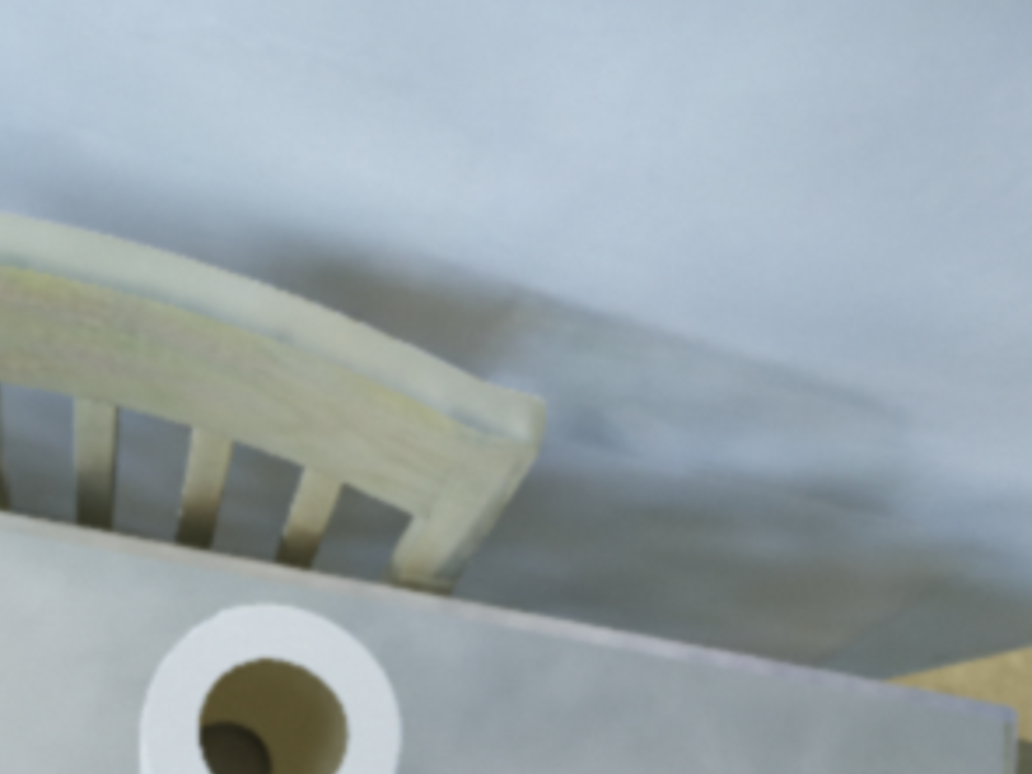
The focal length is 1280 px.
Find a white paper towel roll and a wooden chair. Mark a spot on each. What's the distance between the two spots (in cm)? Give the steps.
White paper towel roll: at (285, 684), depth ≈ 47.5 cm
Wooden chair: at (5, 309), depth ≈ 58.4 cm
Gap in the image plane ≈ 21.6 cm
Depth gap = 58.4 − 47.5 = 10.9 cm
Distance = √(gap in the image plane² + depth gap²) = √(21.6² + 10.9²) = 24.2 cm
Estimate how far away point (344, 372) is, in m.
0.591
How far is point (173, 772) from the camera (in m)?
0.396
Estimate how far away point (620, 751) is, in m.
0.730
